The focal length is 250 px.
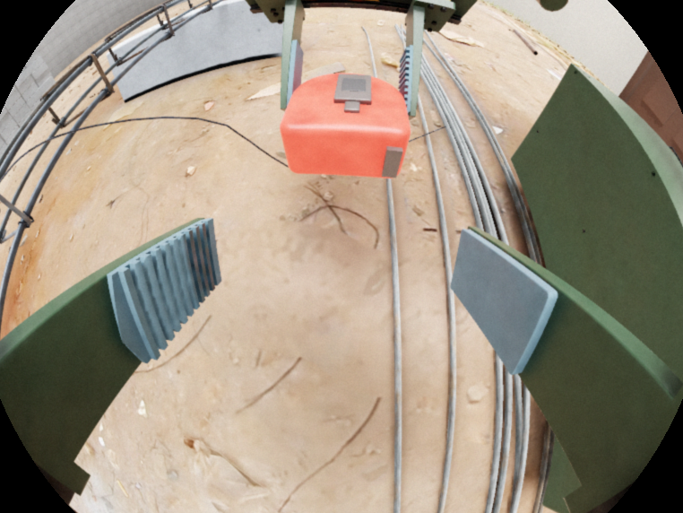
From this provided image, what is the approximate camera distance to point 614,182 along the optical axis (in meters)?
0.135

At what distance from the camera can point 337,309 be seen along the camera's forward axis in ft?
0.946

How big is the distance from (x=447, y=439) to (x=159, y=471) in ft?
1.220

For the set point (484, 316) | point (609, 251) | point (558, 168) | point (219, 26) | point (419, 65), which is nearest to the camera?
point (484, 316)

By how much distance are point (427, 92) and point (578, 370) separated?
61.5 centimetres

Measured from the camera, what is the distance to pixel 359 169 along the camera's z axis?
13.3 centimetres

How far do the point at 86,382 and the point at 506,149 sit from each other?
599 mm

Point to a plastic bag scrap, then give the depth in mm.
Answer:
(211, 486), 190 mm

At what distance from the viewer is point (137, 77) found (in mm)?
459

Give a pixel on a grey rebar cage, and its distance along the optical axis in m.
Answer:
[170, 33], 0.241 m

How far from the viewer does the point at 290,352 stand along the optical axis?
0.268 metres

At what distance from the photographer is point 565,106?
0.182 meters

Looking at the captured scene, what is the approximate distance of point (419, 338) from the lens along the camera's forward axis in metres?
0.276

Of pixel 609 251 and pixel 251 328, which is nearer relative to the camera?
pixel 609 251

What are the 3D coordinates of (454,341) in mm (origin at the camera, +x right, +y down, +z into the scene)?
(132, 98, 265)

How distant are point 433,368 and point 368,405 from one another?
85 millimetres

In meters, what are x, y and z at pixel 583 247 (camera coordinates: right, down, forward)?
(0.260, -0.009, 0.186)

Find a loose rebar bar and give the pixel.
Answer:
[399, 405]

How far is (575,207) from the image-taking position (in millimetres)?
196

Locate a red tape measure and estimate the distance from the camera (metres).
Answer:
[324,131], 0.111 metres

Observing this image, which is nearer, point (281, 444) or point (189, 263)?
point (189, 263)
